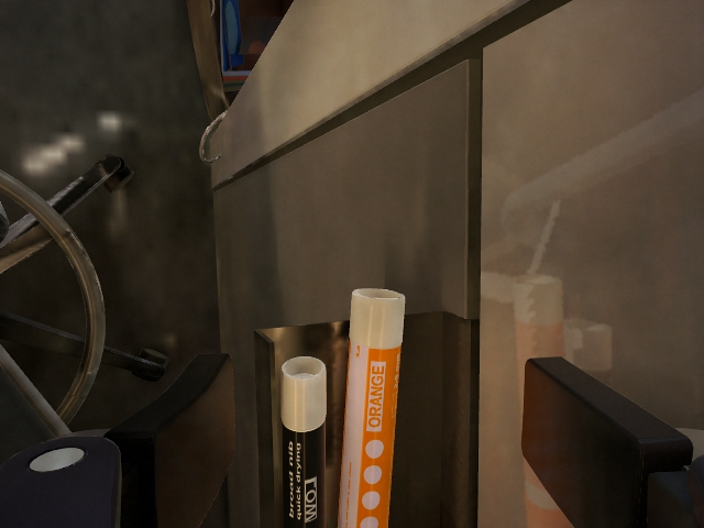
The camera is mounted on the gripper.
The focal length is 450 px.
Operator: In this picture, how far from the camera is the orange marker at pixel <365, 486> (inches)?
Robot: Somewhere near 5.9 inches.
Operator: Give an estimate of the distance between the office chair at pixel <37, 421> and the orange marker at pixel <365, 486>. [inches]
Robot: Just about 8.4 inches.
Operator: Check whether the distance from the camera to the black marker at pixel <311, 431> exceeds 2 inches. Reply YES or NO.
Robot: YES.
